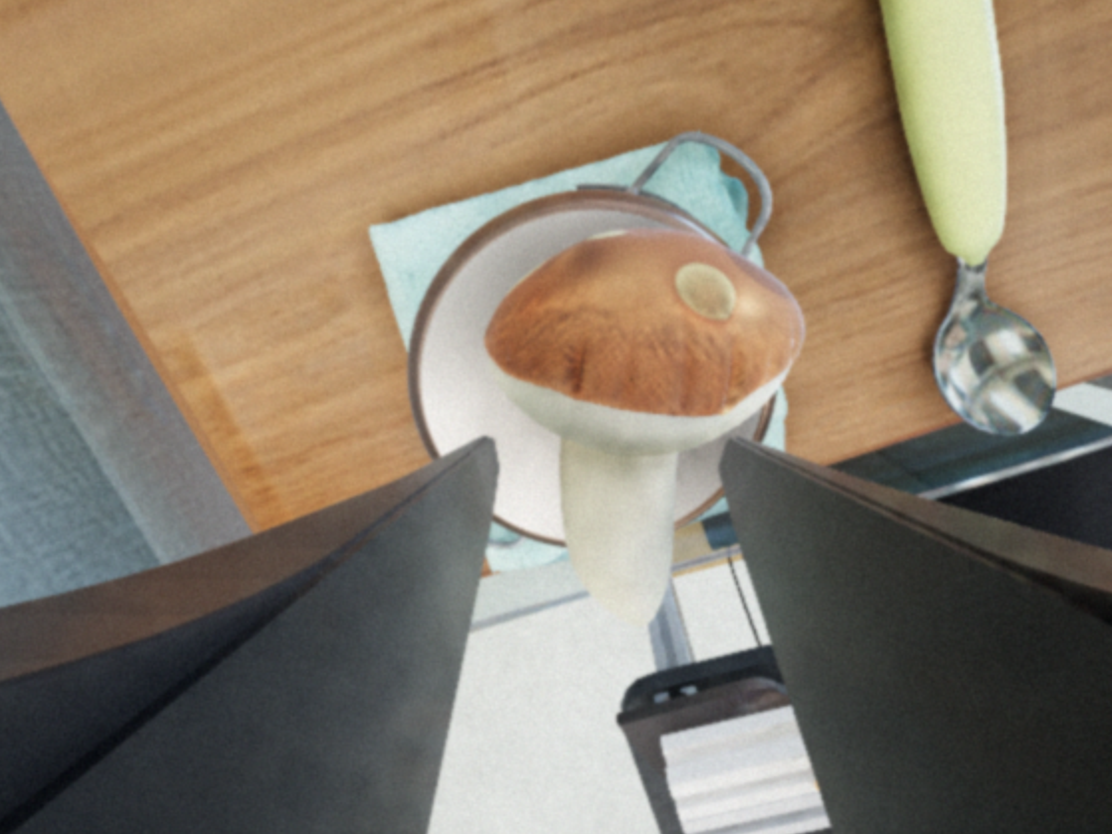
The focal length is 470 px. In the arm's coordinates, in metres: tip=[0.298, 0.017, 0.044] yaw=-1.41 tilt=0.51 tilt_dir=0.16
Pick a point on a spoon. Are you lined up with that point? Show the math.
Spoon: pixel (965, 92)
Spot straight below the gripper: (608, 442)
Gap right in the picture ~ 0.087 m
Gap up in the picture ~ 0.081 m
Picture right, in the arm's axes = (cos(yaw), sin(yaw)) = (cos(-1.41), sin(-1.41)) = (0.160, -0.987)
Picture up, in the arm's axes = (-sin(yaw), cos(yaw)) = (0.987, 0.160)
Move = gap right * picture right + gap up * picture up = 0.087 * (0.160, -0.987) + 0.081 * (0.987, 0.160) = (0.094, -0.073) m
Goal = tip + move = (0.298, 0.017) + (0.094, -0.073) = (0.392, -0.056) m
Length of the move = sqrt(0.094**2 + (-0.073)**2) = 0.119 m
Lined up (within 0.02 m)? 0.119 >= 0.02, so no
